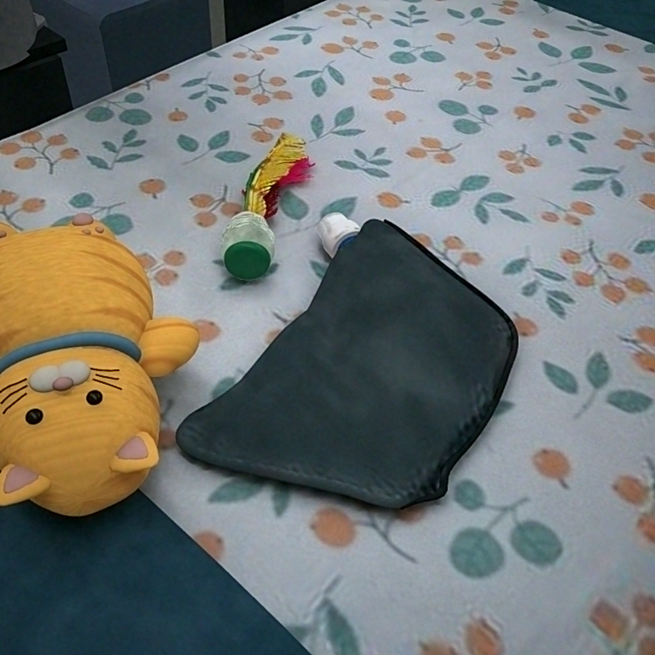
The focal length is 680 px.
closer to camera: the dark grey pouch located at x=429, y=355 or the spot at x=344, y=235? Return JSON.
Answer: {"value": "dark grey pouch located at x=429, y=355"}
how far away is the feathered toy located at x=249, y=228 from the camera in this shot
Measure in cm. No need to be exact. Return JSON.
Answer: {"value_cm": 54}
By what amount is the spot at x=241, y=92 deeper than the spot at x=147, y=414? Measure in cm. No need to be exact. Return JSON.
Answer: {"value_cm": 36}
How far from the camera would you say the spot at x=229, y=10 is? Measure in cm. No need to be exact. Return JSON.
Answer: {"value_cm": 110}
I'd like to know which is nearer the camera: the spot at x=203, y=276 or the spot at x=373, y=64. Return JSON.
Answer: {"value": "spot at x=203, y=276"}
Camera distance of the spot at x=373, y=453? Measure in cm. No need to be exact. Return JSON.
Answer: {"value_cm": 44}
